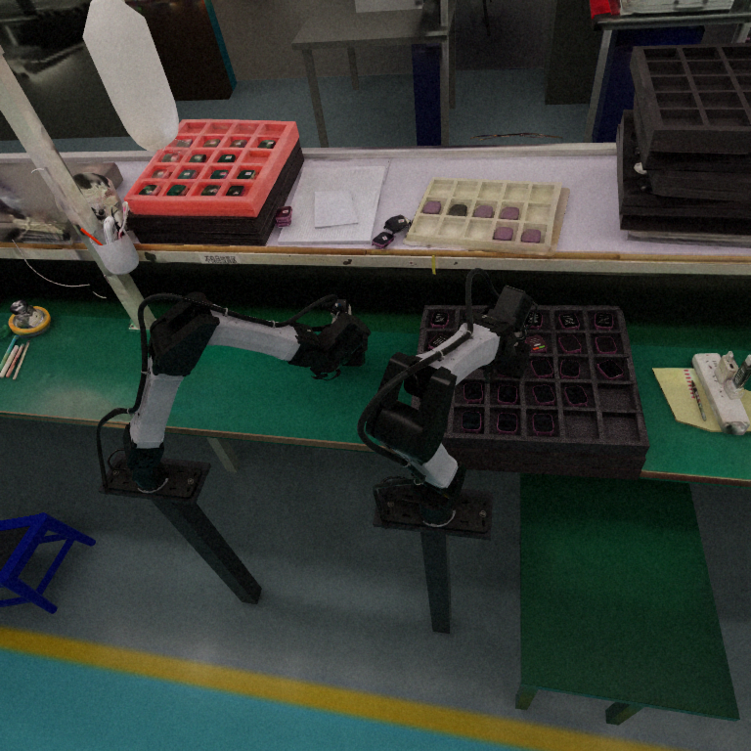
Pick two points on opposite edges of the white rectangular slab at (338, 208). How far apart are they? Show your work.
Actual size ≈ 9.1 cm
Edge pixels: (315, 210), (353, 207)
Size in pixels = √((353 − 315)² + (210 − 207)²) = 38 px
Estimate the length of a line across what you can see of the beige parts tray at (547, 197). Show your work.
Actual size ≈ 31.8 cm
Edge pixels: (417, 208), (563, 220)
Size in pixels = √((563 − 417)² + (220 − 208)²) = 146 px
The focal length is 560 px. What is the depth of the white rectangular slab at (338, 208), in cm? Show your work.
Depth = focal length × actual size / size in pixels = 560 × 9.1 / 38 = 134.1 cm
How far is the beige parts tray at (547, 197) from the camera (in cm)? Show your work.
Depth = focal length × actual size / size in pixels = 560 × 31.8 / 146 = 122.0 cm
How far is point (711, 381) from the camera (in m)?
1.164
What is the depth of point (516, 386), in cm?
113.8
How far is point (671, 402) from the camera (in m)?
1.173
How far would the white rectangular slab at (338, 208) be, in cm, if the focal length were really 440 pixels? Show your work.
Depth = focal length × actual size / size in pixels = 440 × 9.1 / 38 = 105.4 cm
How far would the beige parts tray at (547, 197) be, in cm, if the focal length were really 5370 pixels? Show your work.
Depth = focal length × actual size / size in pixels = 5370 × 31.8 / 146 = 1169.6 cm
